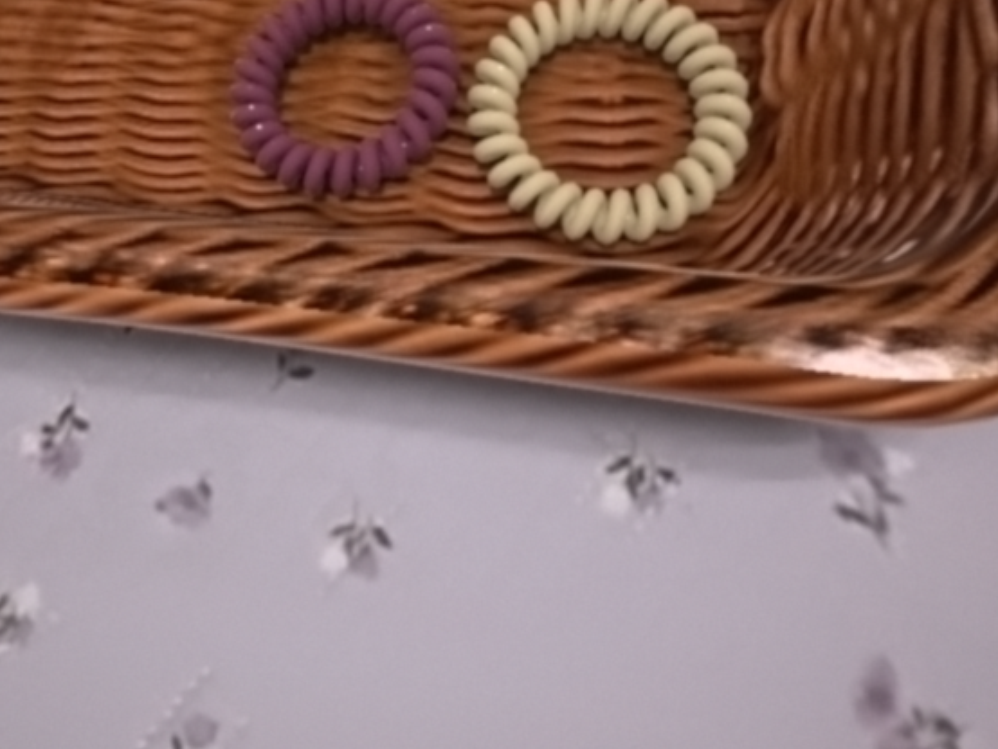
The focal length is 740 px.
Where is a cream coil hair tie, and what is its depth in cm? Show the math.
Pixel: (622, 207)
Edge pixels: (481, 80), (745, 151)
Apparent size = √((745 − 481)² + (151 − 80)²) = 273 px
Actual size ≈ 5.4 cm
Depth = focal length × actual size ÷ apparent size = 740 × 5.4 ÷ 273 = 14.6 cm
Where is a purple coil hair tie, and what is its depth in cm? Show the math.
Pixel: (418, 36)
Edge pixels: (241, 141), (446, 30)
Apparent size = √((446 − 241)² + (141 − 30)²) = 233 px
Actual size ≈ 4.8 cm
Depth = focal length × actual size ÷ apparent size = 740 × 4.8 ÷ 233 = 15.2 cm
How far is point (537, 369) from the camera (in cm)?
8.7
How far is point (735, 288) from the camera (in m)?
0.082
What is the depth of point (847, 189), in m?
0.119
